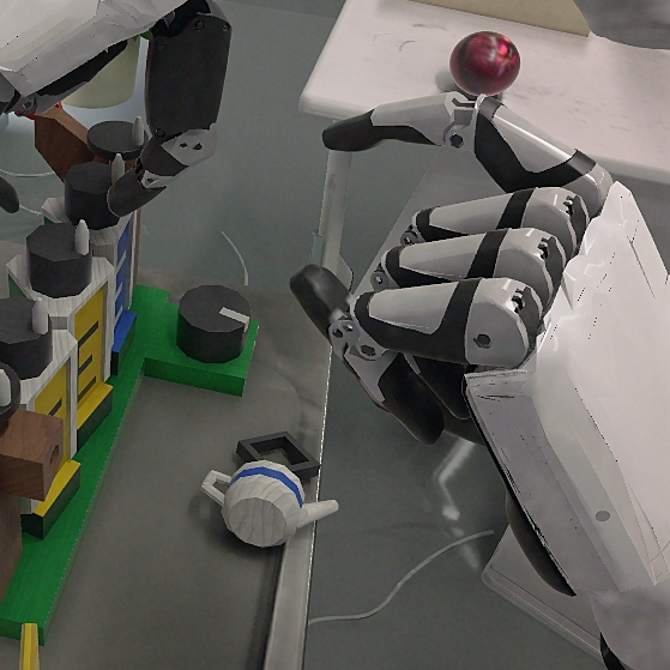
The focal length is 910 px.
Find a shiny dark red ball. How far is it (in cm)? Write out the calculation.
Position in the image: (484, 74)
Opposite edges: (449, 63), (519, 63)
Span in the image = 519 − 449 = 70 px
Actual span ≈ 7.0 cm
Distance from the camera = focal length × actual span / span in the image = 910 × 7.0 / 70 = 91.0 cm
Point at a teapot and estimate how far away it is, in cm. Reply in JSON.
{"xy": [251, 511], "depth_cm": 44.3}
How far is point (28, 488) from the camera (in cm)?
35.5
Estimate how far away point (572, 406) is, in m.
0.204
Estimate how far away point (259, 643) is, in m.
0.424
